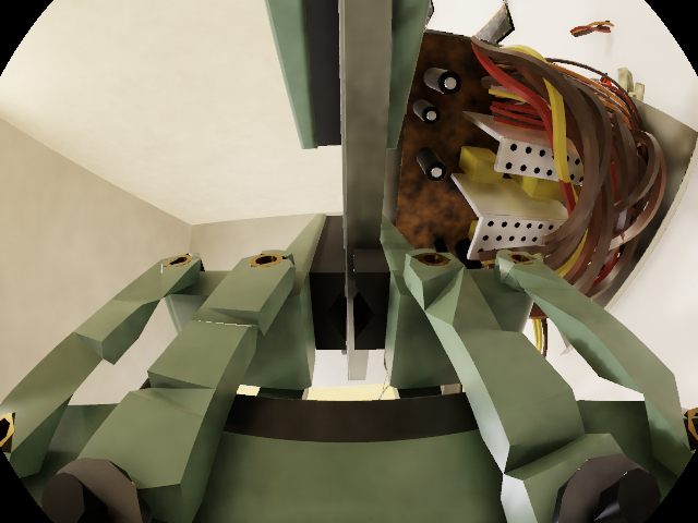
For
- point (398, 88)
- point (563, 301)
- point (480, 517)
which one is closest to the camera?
point (480, 517)

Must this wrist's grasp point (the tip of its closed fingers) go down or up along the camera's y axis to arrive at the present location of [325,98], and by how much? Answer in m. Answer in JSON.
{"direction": "up", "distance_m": 0.032}

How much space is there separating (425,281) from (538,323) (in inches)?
3.19

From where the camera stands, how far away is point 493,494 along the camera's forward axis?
0.046ft

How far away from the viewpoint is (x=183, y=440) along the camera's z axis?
0.015 metres

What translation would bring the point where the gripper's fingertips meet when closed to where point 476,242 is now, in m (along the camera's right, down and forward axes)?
(0.055, -0.002, 0.005)

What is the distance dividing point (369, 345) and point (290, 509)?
0.050 m

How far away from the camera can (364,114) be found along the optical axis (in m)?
0.046

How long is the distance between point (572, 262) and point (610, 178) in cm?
3.7

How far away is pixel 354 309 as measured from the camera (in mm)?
75

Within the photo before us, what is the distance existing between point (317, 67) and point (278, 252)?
42mm

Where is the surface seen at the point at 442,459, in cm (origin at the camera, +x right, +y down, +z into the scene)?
(0.8, 1.7, 1.8)

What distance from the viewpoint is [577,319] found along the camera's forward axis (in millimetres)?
28

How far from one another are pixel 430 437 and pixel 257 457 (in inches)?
0.61

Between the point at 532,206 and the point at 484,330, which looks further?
the point at 532,206

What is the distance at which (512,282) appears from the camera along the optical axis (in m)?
0.044

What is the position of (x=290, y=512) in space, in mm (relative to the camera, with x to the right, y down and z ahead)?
(-4, 19, 14)

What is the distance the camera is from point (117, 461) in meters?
0.011

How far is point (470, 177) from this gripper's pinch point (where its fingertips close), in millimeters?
66

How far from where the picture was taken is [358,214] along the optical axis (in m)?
0.061

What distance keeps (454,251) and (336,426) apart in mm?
163

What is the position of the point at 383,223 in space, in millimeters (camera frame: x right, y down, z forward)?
(11, -12, 87)

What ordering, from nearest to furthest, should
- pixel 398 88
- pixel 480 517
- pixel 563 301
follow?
1. pixel 480 517
2. pixel 563 301
3. pixel 398 88

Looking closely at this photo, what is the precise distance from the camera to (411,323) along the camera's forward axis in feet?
0.153

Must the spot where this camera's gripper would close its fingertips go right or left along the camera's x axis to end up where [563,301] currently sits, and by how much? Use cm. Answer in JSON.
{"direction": "right", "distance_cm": 3.4}

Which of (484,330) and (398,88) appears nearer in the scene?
(484,330)

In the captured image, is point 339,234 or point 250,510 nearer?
point 250,510
